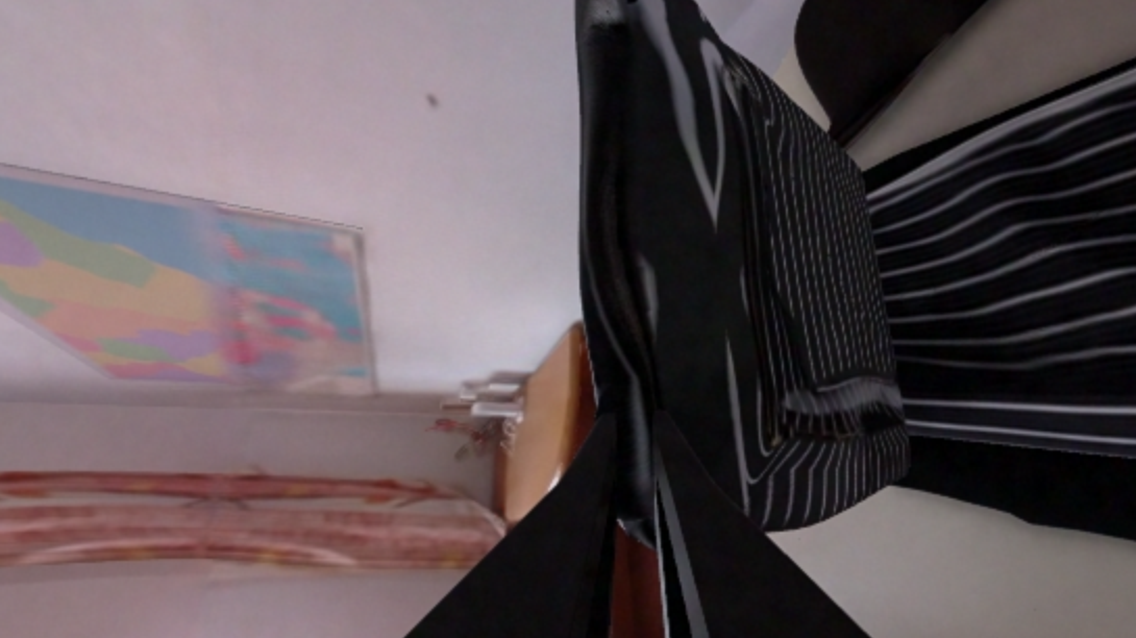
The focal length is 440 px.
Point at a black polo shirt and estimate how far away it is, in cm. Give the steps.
Location: (1118, 495)
Edges: (1076, 531), (1090, 454)
Size in pixels = √((1090 − 1076)² + (531 − 454)²) = 78 px
True size ≈ 3.9 cm
Depth = focal length × true size / size in pixels = 440 × 3.9 / 78 = 22.0 cm
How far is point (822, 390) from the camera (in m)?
0.164
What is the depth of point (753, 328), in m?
0.131
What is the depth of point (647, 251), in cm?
11.4
